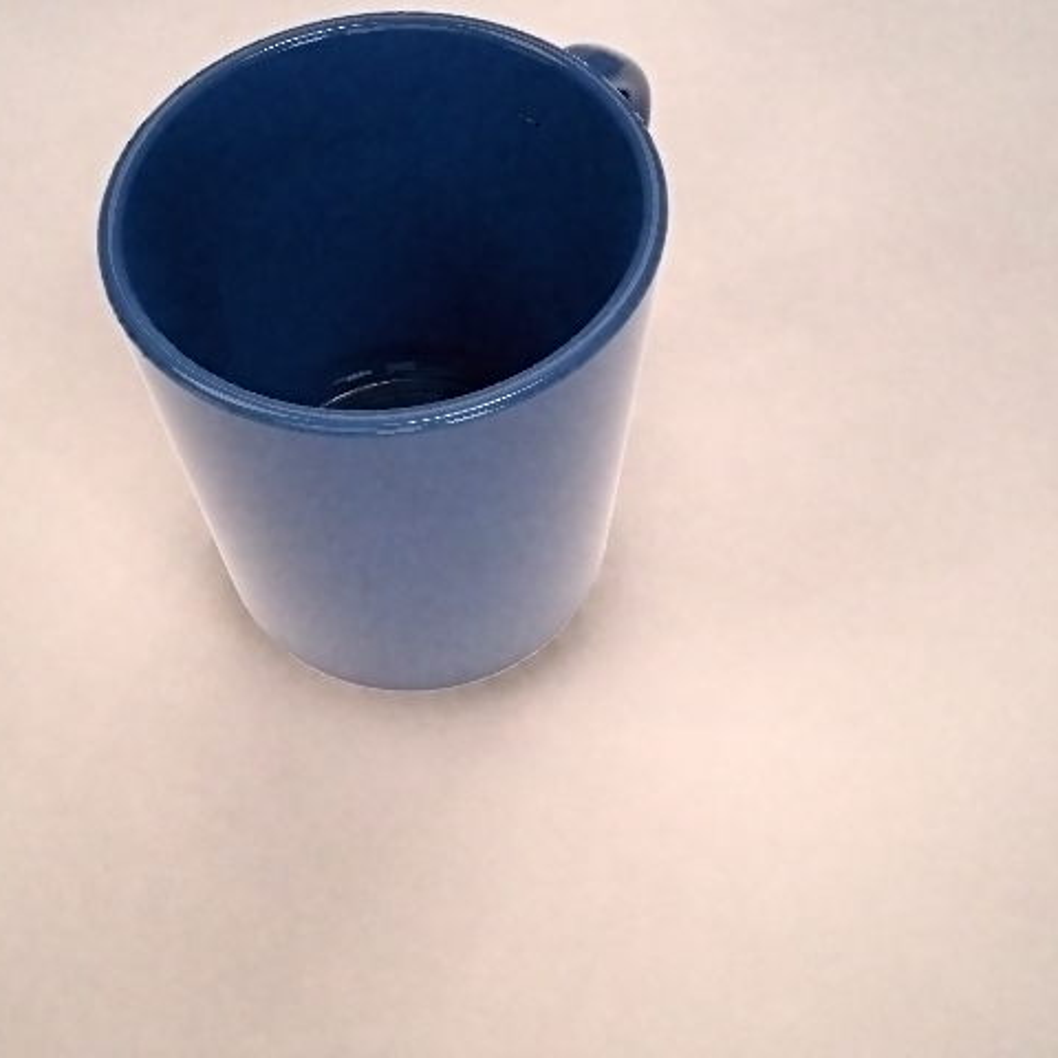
length (the mug): 0.11 m
the mug physical width: 0.07 m
